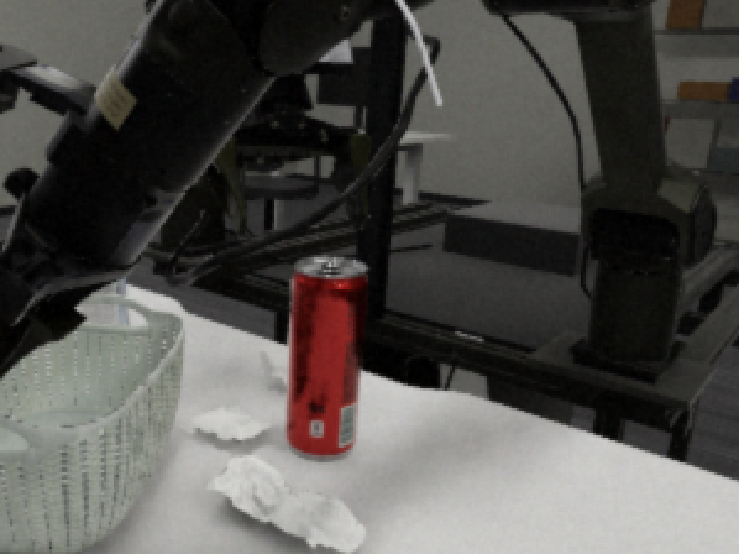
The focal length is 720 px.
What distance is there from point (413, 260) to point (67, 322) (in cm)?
93.7

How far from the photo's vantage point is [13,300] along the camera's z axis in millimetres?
259

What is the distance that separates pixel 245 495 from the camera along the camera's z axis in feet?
1.500

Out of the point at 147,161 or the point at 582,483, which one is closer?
the point at 147,161

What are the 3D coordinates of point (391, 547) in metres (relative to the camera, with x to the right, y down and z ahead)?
(0.013, 0.169, 0.451)

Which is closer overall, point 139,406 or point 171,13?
point 171,13

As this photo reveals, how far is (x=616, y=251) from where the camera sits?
670 millimetres

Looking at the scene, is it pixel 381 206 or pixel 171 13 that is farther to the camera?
pixel 381 206

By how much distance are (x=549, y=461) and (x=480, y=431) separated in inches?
2.44

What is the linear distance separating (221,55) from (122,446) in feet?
0.791

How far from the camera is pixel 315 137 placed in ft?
1.982

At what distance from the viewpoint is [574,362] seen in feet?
2.297

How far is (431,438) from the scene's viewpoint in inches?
23.44

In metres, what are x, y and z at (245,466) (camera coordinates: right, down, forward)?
(-0.081, 0.124, 0.461)

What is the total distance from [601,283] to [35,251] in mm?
527

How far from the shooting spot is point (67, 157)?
0.289 m

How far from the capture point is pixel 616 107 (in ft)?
1.860
